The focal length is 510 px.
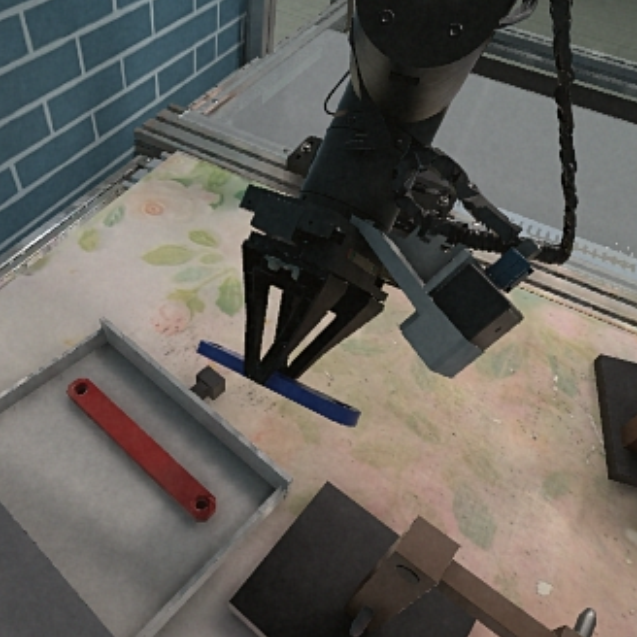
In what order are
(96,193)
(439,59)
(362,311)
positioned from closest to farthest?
1. (439,59)
2. (362,311)
3. (96,193)

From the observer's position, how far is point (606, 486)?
0.430m

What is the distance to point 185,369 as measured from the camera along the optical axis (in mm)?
442

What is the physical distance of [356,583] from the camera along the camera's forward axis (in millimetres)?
328

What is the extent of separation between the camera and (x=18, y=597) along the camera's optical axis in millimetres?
260

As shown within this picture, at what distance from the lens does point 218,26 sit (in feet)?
2.578

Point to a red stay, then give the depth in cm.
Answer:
(136, 451), 36.3 cm

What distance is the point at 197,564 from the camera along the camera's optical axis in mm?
325

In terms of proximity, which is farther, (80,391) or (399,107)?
(80,391)

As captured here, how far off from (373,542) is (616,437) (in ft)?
0.784

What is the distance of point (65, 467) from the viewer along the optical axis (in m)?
0.355

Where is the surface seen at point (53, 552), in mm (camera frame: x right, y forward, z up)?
(-177, 314, -156)

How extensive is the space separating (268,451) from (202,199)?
33.1cm

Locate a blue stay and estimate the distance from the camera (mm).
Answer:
(288, 387), 290 mm

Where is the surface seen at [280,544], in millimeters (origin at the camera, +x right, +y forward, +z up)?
(-26, 337, -155)

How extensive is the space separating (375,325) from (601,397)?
21.1cm

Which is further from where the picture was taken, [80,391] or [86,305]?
[86,305]

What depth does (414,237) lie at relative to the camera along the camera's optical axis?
0.277 metres

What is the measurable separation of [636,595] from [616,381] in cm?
18.8
